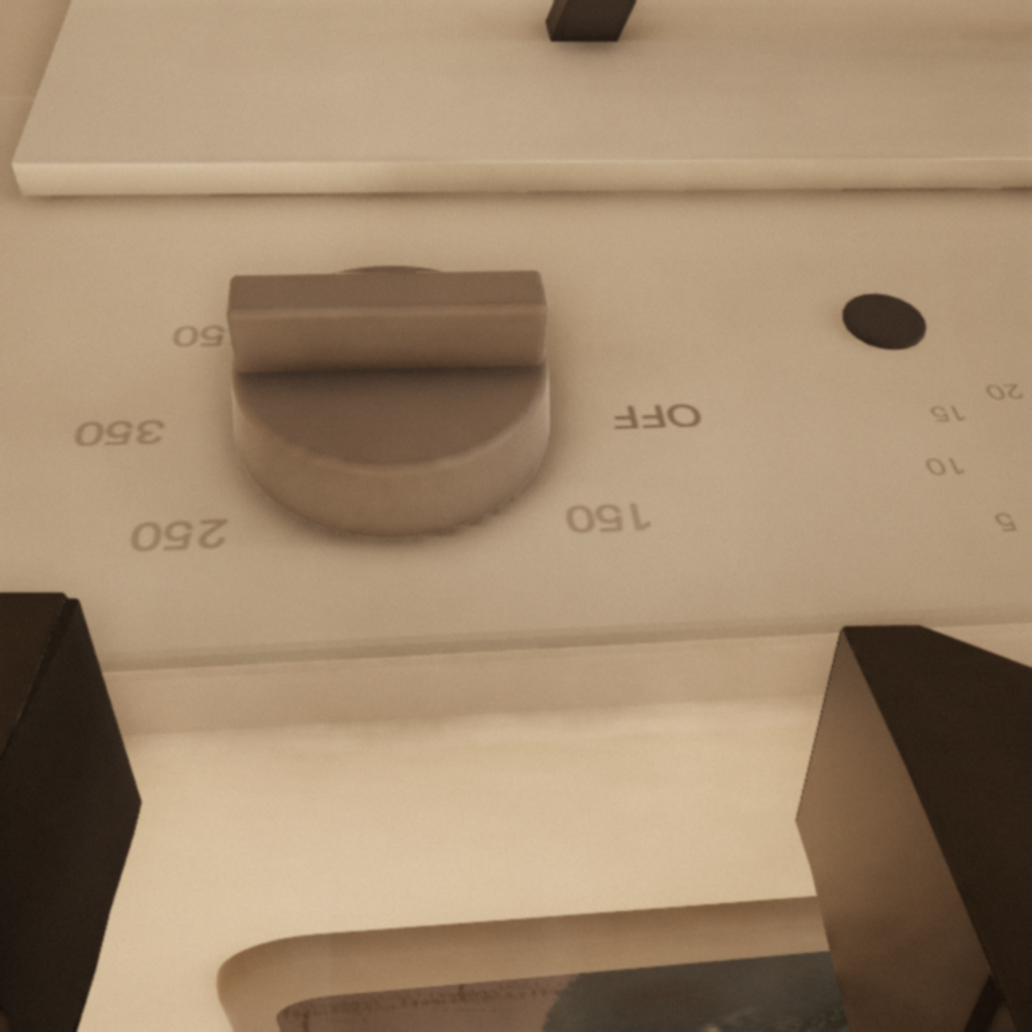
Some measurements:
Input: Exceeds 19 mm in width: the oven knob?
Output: yep
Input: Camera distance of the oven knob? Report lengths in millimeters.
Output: approx. 118 mm
